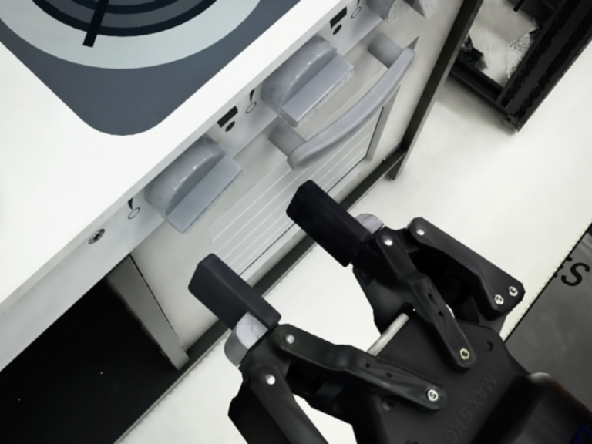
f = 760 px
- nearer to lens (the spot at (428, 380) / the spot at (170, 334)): The spot at (428, 380).
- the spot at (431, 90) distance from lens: 0.640 m.
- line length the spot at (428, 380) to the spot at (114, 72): 0.161 m.
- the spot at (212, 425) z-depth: 0.743 m.
